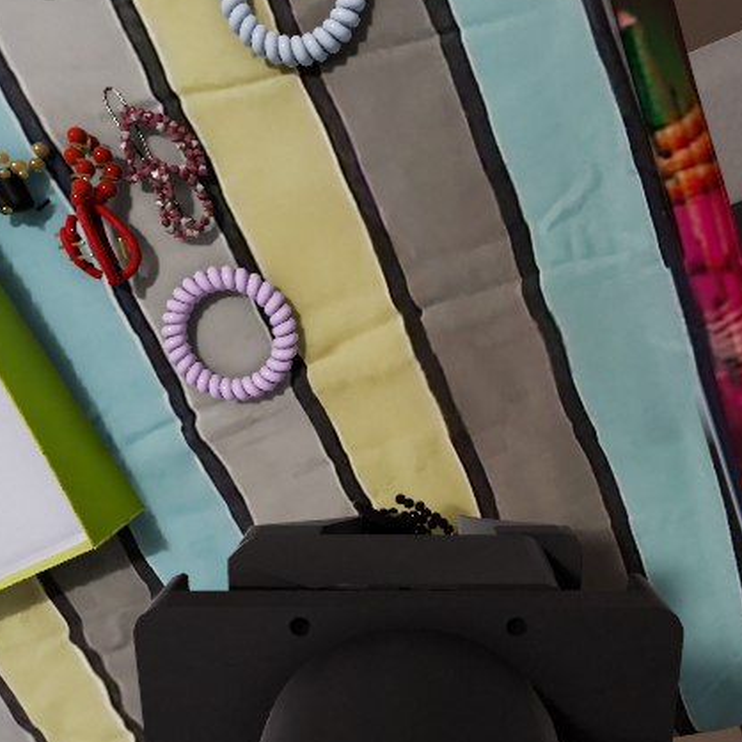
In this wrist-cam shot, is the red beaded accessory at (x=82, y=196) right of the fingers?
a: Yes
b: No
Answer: b
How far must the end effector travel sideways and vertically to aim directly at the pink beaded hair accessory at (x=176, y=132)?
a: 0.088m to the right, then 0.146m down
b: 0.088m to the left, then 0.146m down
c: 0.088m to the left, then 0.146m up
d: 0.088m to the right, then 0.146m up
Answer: c
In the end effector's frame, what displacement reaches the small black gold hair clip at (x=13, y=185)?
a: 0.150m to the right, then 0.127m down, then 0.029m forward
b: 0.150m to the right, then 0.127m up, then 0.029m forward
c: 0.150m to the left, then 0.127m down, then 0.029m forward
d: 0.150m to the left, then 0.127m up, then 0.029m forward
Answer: d
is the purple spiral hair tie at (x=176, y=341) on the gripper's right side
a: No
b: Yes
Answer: a
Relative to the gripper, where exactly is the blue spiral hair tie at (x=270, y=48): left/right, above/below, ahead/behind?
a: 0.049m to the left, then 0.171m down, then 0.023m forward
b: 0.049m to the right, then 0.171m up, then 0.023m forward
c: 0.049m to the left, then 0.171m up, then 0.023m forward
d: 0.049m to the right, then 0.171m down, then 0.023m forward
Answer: c
